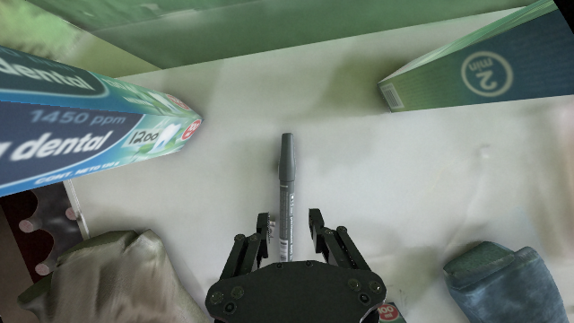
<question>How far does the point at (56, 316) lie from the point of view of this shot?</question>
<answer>0.159 m.</answer>
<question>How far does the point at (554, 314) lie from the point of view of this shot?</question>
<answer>0.215 m.</answer>
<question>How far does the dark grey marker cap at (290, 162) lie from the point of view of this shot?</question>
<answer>0.193 m.</answer>
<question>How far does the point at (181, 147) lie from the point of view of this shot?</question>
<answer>0.200 m.</answer>
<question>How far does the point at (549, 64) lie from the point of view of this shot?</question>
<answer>0.080 m.</answer>
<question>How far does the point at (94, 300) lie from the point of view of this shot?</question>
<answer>0.169 m.</answer>
